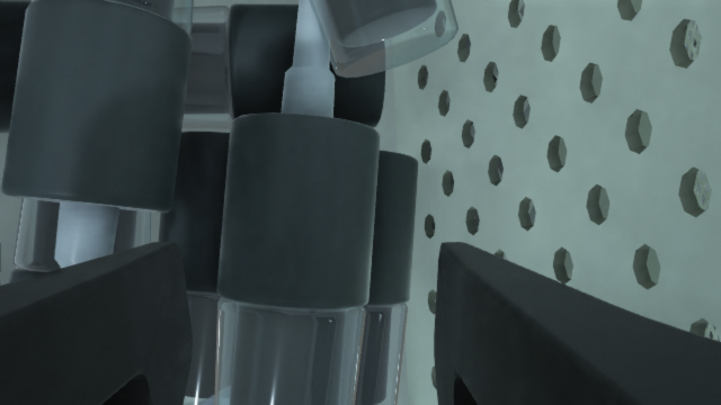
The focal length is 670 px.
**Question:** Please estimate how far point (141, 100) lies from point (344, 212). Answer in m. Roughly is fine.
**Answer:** roughly 0.03 metres

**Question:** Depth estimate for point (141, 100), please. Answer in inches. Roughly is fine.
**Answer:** The camera is 3 inches from point (141, 100).

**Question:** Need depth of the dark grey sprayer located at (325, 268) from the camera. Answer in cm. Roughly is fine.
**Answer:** Its depth is about 8 centimetres.

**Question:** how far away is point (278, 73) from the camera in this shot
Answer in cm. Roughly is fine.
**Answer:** It's 10 centimetres away.

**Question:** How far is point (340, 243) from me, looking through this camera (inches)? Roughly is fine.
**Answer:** The depth is 3 inches.

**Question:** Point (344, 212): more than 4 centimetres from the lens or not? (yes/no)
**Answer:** yes

